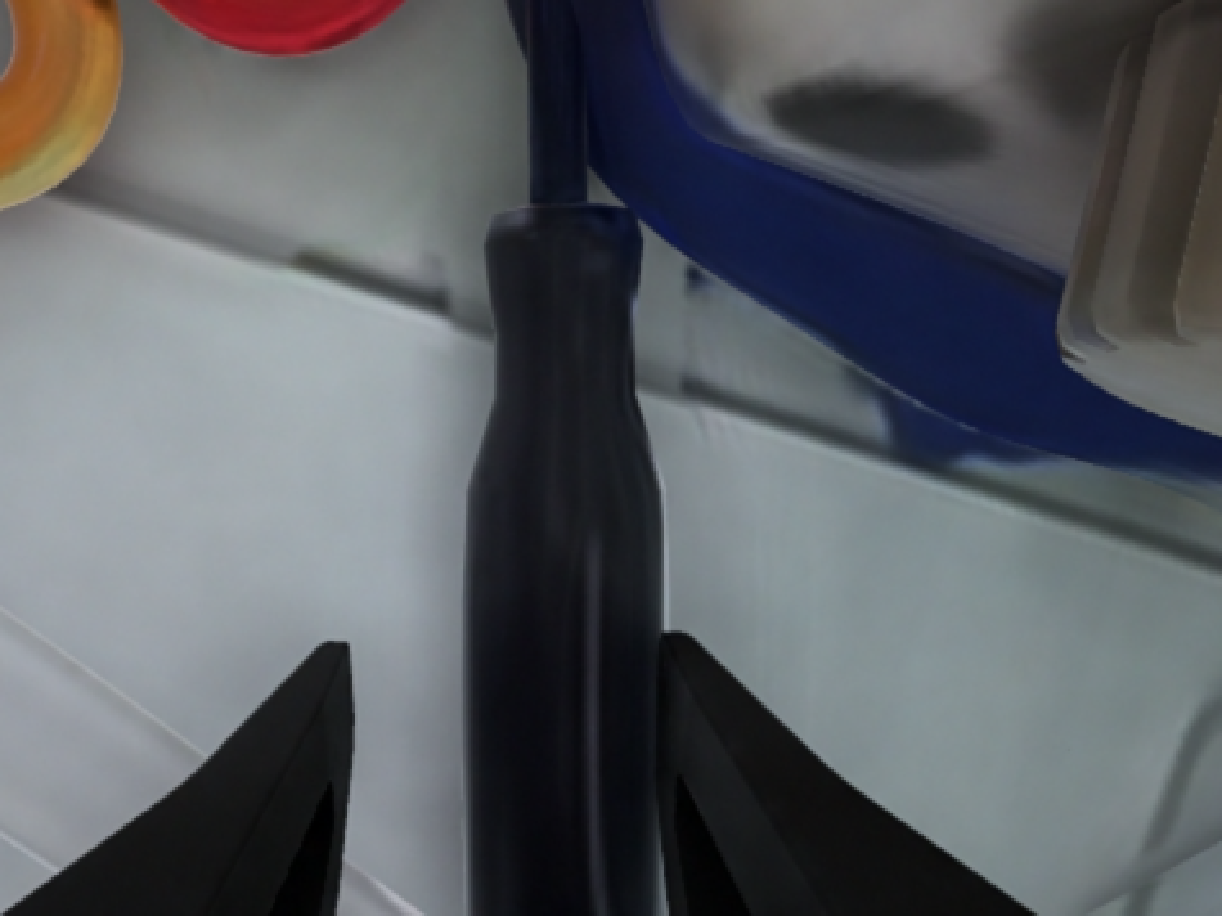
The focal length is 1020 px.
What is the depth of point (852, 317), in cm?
12.5
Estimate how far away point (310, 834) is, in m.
0.101
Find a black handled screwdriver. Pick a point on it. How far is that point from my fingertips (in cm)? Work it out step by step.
Where the fingertips would meet: pixel (502, 682), depth: about 11.4 cm
Black handled screwdriver: pixel (564, 801), depth: about 10.7 cm
Ahead = object depth - fingertip depth = 10.7 - 11.4 = -0.7 cm
Right of the fingertips: about 0.6 cm
Down from the fingertips: about 1.1 cm
Total distance = sqrt(ahead^2 + right^2 + down^2) = sqrt((-0.7)^2 + 0.6^2 + 1.1^2) = 1.4 cm
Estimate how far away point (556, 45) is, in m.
0.108
